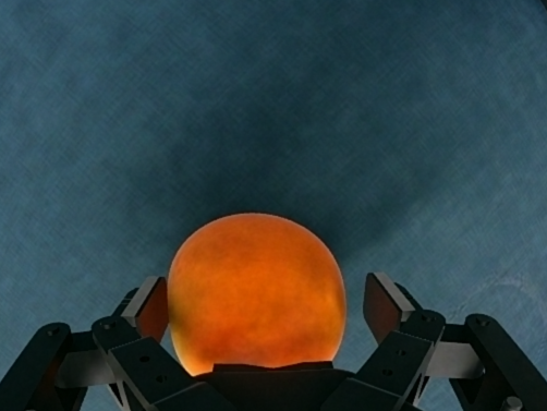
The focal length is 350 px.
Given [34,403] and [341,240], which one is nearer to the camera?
[34,403]

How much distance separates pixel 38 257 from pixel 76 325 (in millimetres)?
47

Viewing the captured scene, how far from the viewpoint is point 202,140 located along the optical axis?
6.45 inches

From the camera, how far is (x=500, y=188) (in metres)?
0.181

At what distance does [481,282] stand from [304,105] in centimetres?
15.3

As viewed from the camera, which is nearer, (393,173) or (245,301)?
(245,301)

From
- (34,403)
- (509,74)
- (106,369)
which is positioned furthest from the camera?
(509,74)

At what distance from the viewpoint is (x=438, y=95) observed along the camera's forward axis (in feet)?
0.550

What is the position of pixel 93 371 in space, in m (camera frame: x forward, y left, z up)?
(0.090, 0.056, -0.051)

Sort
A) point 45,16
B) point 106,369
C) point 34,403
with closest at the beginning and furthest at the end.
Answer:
point 34,403 < point 106,369 < point 45,16

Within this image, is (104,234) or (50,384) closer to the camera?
(50,384)

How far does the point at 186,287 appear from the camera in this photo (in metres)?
0.114

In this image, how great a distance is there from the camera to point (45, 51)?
14.7cm

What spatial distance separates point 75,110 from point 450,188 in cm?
20.4

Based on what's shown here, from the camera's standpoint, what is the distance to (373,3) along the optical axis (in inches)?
6.14

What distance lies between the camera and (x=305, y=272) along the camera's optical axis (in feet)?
0.376

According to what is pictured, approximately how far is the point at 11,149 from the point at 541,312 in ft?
1.212

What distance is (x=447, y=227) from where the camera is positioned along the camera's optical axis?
18.3 centimetres

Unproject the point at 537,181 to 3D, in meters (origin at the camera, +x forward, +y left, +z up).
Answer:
(0.182, -0.171, 0.019)

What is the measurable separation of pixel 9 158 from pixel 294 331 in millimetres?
176

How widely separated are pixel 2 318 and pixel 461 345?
0.830ft

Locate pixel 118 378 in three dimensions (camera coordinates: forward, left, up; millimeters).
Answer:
(77, 40, -45)

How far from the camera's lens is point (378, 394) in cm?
5.9
